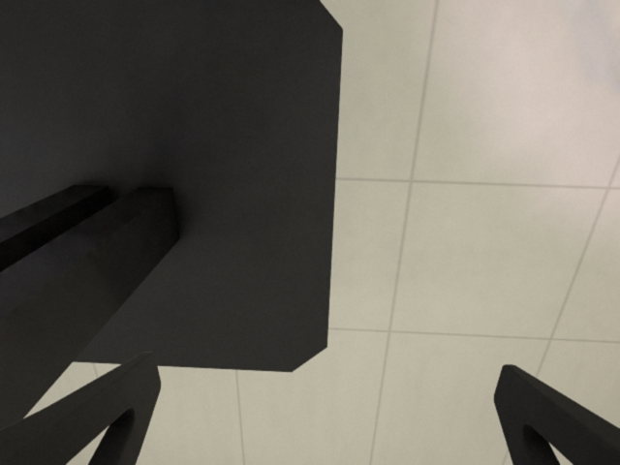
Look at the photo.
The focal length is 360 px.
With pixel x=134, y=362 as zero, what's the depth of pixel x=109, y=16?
It's 13.1 inches farther away.

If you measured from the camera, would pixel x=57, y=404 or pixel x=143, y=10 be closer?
The nearer one is pixel x=57, y=404.

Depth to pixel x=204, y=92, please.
About 18.0 inches from the camera.

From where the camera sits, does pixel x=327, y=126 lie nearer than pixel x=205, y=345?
Yes.

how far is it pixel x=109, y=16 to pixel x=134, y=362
18.9 inches or so.

